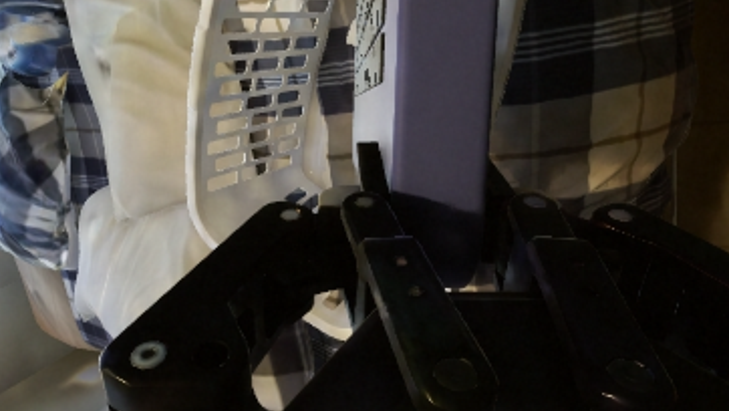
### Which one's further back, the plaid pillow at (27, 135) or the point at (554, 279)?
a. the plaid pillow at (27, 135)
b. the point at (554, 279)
a.

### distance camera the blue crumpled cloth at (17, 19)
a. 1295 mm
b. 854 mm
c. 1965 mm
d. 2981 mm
a.

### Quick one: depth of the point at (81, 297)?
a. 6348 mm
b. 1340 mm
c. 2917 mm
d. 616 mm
b.

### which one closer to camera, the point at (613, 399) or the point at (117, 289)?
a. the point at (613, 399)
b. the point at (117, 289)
a.

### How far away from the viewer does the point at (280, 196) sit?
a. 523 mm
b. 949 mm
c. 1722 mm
b.

